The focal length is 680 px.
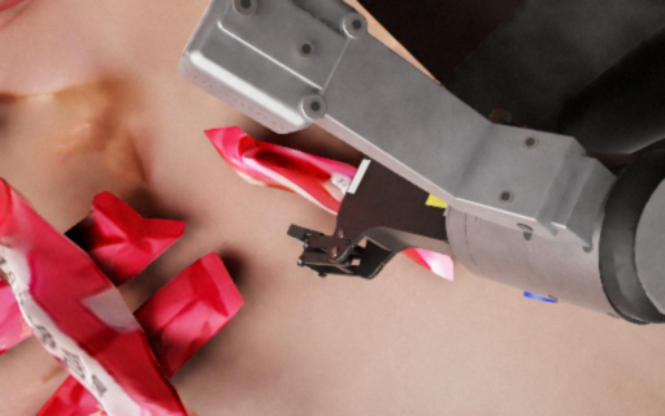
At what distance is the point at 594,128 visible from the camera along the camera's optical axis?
103.2 centimetres

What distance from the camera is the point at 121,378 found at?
0.368m

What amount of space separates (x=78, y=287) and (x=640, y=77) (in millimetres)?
749

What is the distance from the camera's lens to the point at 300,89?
206 mm

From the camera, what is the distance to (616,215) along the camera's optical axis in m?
0.210

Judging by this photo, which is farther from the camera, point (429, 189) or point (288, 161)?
point (288, 161)

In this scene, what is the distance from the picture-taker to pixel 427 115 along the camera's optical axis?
0.222 metres

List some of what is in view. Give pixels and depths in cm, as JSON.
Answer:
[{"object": "red snack packet", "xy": [235, 146], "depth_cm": 40.3}]

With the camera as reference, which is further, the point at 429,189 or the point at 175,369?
the point at 175,369

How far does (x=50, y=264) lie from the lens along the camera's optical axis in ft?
1.232

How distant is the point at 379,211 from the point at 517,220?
125 mm

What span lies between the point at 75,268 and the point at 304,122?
230 millimetres

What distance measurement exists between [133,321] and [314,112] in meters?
0.238

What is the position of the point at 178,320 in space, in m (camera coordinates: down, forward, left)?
(0.066, 0.403, 0.091)

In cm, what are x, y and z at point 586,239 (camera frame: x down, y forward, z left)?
(1.0, 21.5, -8.0)

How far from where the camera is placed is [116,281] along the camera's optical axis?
1.340ft

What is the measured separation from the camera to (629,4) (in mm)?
1181

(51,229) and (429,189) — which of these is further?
(51,229)
